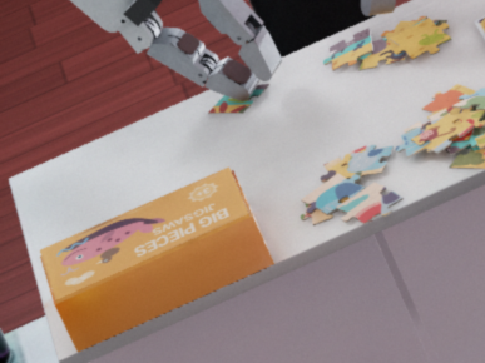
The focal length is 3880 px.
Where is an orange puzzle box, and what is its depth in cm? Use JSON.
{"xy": [197, 249], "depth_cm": 405.5}
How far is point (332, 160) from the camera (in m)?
4.229
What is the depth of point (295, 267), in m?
4.090
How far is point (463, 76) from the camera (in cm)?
429.4
